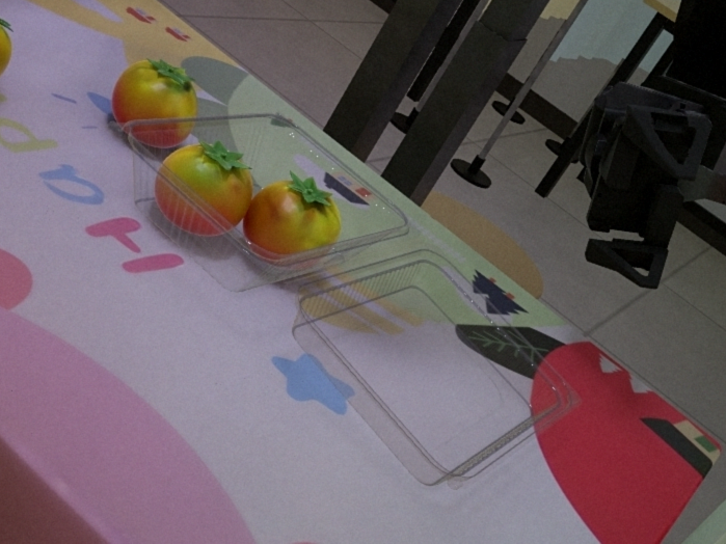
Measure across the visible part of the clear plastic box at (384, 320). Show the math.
Physical span ≈ 34.9 cm
Edges: (174, 117), (518, 450)
Span in pixels = √((518 − 174)² + (450 − 117)²) = 479 px
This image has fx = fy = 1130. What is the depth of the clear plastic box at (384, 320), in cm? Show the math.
Distance = focal length × physical span / span in pixels = 1130 × 34.9 / 479 = 82.3 cm
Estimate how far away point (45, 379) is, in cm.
61.5
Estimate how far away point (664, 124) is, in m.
0.899
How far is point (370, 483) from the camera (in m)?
0.681
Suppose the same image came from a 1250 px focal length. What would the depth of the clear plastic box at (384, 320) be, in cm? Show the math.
Distance = focal length × physical span / span in pixels = 1250 × 34.9 / 479 = 91.1 cm
